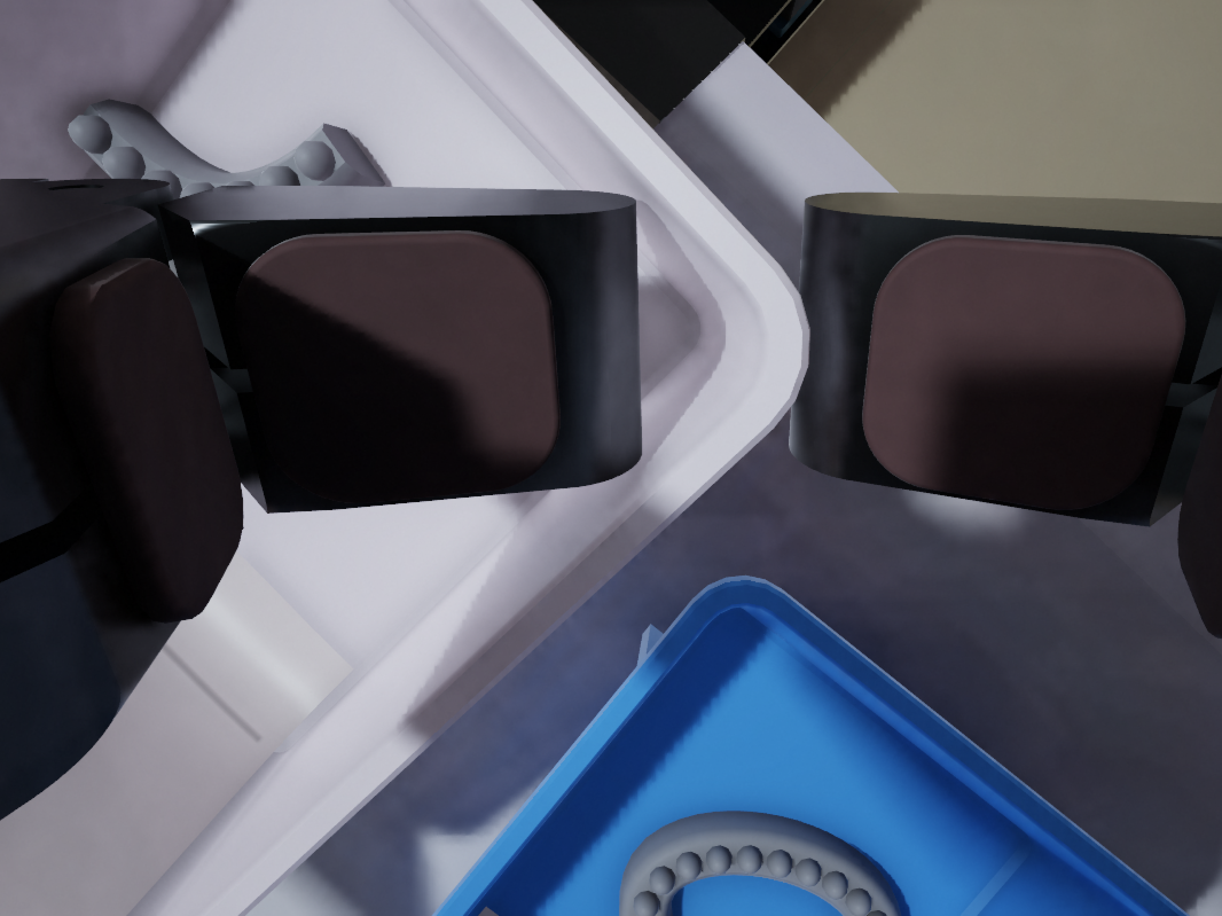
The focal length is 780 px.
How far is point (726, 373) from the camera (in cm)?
10.8
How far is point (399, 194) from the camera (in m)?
0.095
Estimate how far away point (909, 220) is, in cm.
8.5
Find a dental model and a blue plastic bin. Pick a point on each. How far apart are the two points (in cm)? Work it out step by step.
Dental model: pixel (705, 855), depth ≈ 21.8 cm
Blue plastic bin: pixel (736, 738), depth ≈ 22.7 cm
Offset in the image plane ≈ 3.1 cm
Depth offset = 22.7 - 21.8 = 0.9 cm
Distance = √(offset in the image plane² + depth offset²) = √(3.1² + 0.9²) = 3.2 cm
